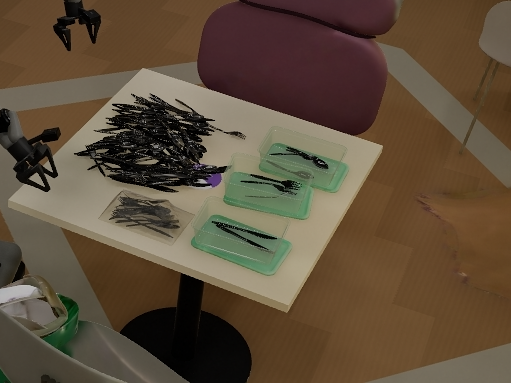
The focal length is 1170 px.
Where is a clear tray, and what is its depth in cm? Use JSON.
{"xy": [278, 145], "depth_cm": 341.1}
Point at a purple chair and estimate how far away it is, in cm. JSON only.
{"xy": [244, 53], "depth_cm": 398.7}
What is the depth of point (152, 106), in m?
3.513
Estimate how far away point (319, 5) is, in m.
3.847
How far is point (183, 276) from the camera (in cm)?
348.5
